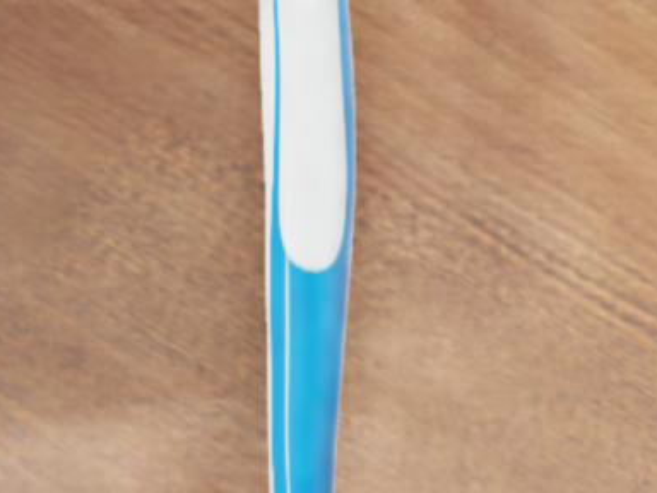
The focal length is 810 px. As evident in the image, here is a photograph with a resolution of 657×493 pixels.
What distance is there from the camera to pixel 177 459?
12.3 centimetres

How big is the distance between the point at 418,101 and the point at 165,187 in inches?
1.69

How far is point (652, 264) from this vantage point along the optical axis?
130mm

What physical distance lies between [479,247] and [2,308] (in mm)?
75

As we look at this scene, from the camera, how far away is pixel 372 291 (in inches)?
5.01

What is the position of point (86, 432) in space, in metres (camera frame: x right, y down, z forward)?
(-0.037, 0.028, 0.123)

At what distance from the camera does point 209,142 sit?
129 millimetres

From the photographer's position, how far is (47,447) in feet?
0.40

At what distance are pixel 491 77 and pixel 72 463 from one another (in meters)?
0.09

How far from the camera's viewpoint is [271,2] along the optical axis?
0.290ft

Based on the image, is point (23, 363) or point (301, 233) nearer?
point (301, 233)

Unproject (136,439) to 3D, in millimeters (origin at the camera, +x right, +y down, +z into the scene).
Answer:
(-29, 29, 123)

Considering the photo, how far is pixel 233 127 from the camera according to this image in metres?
0.13

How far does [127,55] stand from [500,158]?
0.204ft

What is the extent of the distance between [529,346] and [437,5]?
57 millimetres

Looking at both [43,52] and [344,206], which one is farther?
[43,52]

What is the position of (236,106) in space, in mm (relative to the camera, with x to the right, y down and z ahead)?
(-15, -22, 130)

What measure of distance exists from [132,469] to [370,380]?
38 mm

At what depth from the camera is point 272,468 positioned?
8.7 centimetres

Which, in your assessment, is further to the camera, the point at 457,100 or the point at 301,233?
the point at 457,100

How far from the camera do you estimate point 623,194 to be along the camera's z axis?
13.1cm
